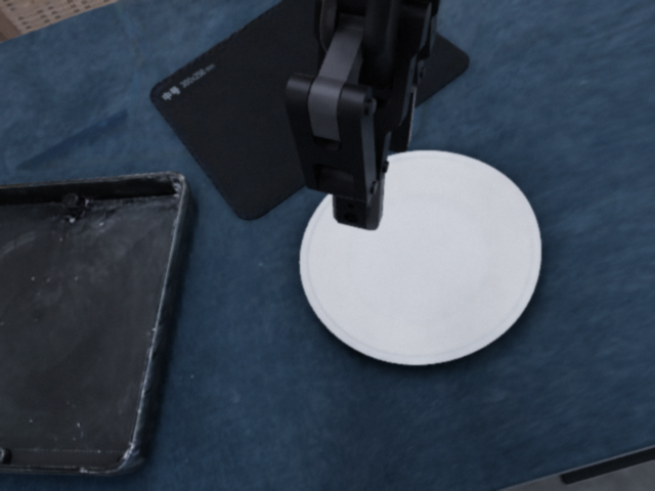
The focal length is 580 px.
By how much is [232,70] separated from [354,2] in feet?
1.748

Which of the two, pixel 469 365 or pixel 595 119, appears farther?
pixel 595 119

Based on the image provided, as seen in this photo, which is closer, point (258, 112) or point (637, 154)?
point (637, 154)

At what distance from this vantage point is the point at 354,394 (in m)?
0.474

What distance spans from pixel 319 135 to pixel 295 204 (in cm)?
39.0

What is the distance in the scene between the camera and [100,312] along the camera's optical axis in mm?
559

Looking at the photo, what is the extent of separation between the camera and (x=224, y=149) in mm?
623

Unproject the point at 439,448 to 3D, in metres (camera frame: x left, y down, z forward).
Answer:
(-0.086, 0.156, 0.442)

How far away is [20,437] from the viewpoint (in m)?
0.515

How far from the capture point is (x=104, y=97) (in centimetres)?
70.6

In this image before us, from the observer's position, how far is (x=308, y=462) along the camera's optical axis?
45.7cm

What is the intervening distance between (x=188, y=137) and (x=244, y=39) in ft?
0.495

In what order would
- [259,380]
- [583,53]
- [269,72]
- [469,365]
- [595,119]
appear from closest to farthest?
[469,365] → [259,380] → [595,119] → [583,53] → [269,72]

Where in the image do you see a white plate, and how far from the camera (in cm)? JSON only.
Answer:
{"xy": [483, 260], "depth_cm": 50.4}

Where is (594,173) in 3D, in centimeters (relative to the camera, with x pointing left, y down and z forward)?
(-24.2, -6.5, 52.2)

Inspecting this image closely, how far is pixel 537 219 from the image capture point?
51.2 cm

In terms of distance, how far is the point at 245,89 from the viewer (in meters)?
0.658

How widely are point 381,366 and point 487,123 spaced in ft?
0.872
